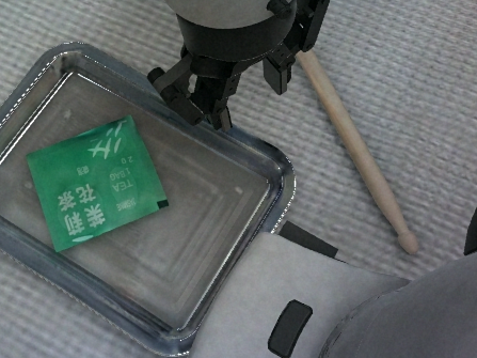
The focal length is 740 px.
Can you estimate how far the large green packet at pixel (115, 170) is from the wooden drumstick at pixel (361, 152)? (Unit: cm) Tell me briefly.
About 20.4cm, straight-line.

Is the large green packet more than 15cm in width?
No.

